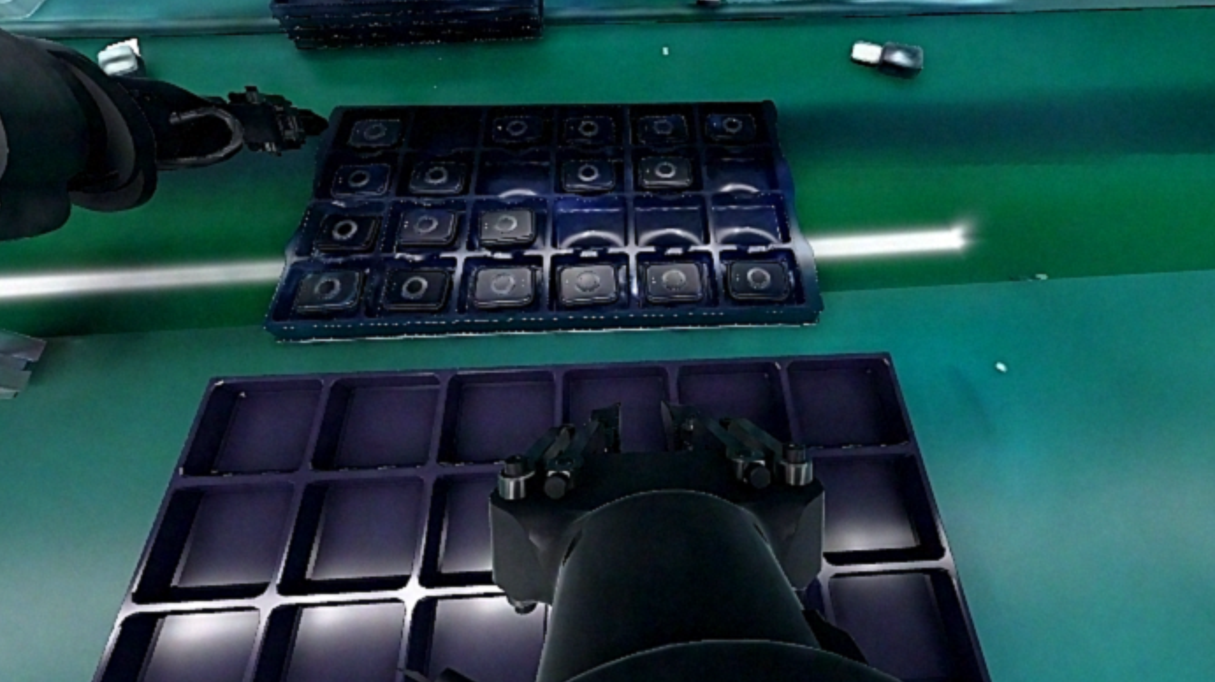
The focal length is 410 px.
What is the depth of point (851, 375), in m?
0.28
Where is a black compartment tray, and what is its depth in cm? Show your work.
Location: (702, 224)
Endpoints: (299, 224), (794, 208)
Apparent size = √((794 − 299)² + (224 − 208)²) = 495 px
Actual size ≈ 45.1 cm
Distance = focal length × actual size ÷ apparent size = 410 × 45.1 ÷ 495 = 37.4 cm
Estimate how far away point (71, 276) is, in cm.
36.1
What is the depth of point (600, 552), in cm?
7.4
